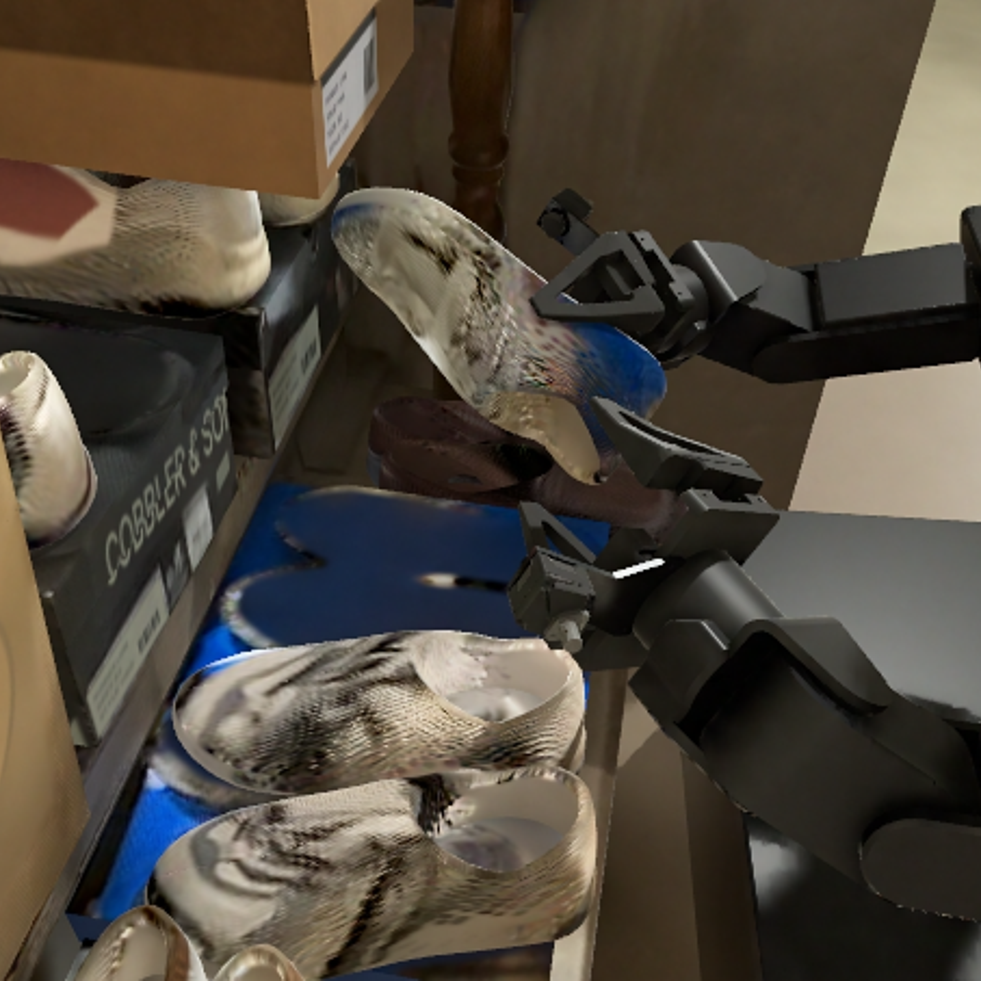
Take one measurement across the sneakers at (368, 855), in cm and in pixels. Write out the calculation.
Actual span: about 9.0 cm
Edges: (357, 786), (387, 963)
Apparent span = sqrt((387 - 357)^2 + (963 - 786)^2) = 180 px
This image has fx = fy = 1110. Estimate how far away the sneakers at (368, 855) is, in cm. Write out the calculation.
Distance from the camera = focal length * actual span / apparent span = 1110 * 9.0 / 180 = 55.5 cm
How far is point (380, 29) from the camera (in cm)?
63.9
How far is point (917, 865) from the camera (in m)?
0.43
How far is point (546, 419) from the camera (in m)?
0.70
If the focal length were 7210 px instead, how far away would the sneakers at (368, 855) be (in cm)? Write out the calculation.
Distance from the camera = focal length * actual span / apparent span = 7210 * 9.0 / 180 = 360.5 cm
